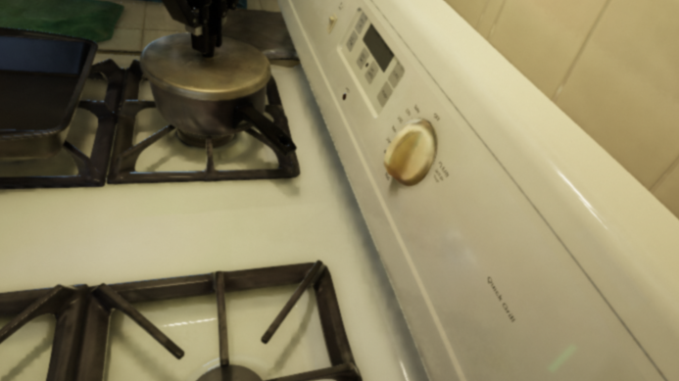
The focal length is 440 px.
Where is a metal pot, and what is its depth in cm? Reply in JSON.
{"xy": [176, 112], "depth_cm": 54.1}
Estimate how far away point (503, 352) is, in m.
0.249
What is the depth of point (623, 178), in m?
0.243
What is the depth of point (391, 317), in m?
0.454
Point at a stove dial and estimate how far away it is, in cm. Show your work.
Position in the image: (412, 161)
Edges: (395, 179), (430, 125)
Apparent size = √((430 − 395)² + (179 − 125)²) = 64 px
True size ≈ 5.3 cm
Depth = focal length × true size ÷ apparent size = 440 × 5.3 ÷ 64 = 36.4 cm
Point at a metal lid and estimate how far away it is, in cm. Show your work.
Position in the image: (246, 61)
Edges: (140, 64), (270, 64)
Apparent size = 270 − 140 = 130 px
True size ≈ 15.9 cm
Depth = focal length × true size ÷ apparent size = 440 × 15.9 ÷ 130 = 53.8 cm
